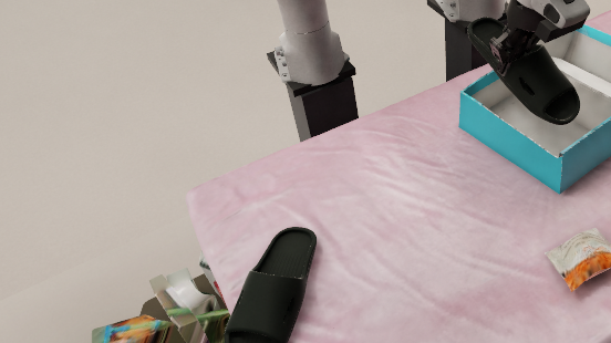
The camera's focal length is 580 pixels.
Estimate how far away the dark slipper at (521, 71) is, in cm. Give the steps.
True size ≈ 9.8 cm
Opposite edges: (504, 85), (547, 51)
Size in pixels = sqrt((547 - 504)^2 + (85 - 51)^2) = 55 px
Distance = focal length * true size / size in pixels = 580 * 9.8 / 55 = 103.3 cm
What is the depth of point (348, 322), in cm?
96.2
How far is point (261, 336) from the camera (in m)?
0.944
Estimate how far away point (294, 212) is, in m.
1.155
